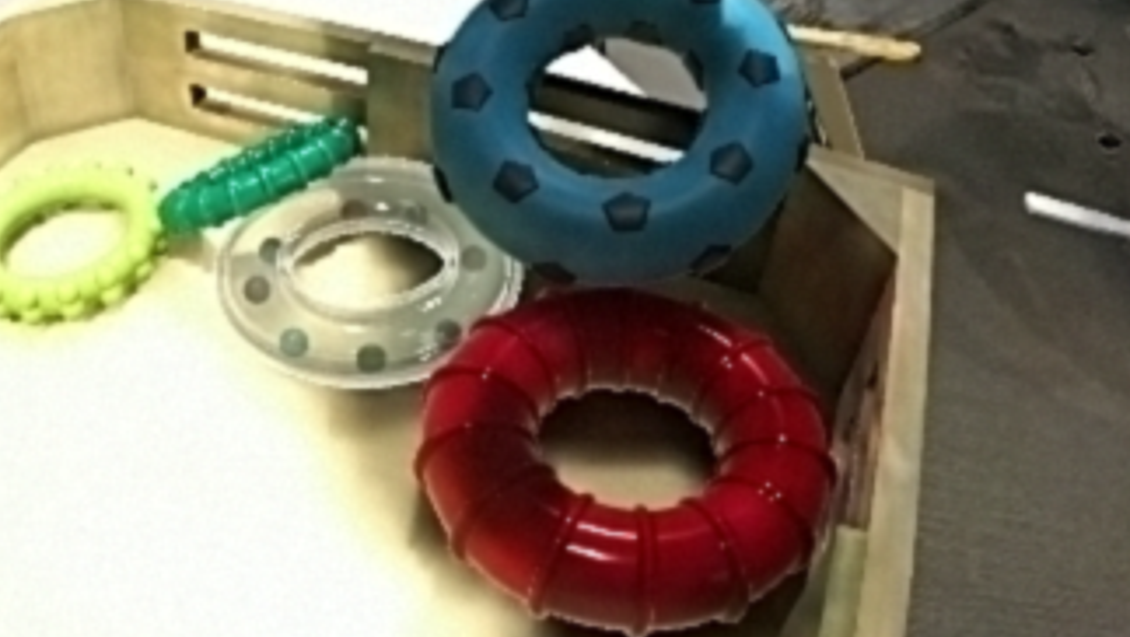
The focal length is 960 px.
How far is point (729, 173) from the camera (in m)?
0.220
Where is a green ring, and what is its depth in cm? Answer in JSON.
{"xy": [225, 187], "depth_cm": 23.0}
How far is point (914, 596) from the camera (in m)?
1.463
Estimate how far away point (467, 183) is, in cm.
22.3
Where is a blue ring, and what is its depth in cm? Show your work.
Pixel: (488, 127)
Edge pixels: (430, 117), (807, 117)
Size in pixels = 807 - 430 = 377 px
Real size ~ 9.2 cm
Distance = focal length * real size / size in pixels = 960 * 9.2 / 377 = 23.4 cm
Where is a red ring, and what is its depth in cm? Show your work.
Pixel: (526, 379)
Edge pixels: (421, 430), (832, 495)
Size in pixels = sqrt((832 - 421)**2 + (495 - 430)**2) = 416 px
Real size ~ 8.9 cm
Distance = focal length * real size / size in pixels = 960 * 8.9 / 416 = 20.5 cm
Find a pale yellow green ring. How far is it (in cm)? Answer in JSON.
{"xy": [1, 222], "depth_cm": 24.0}
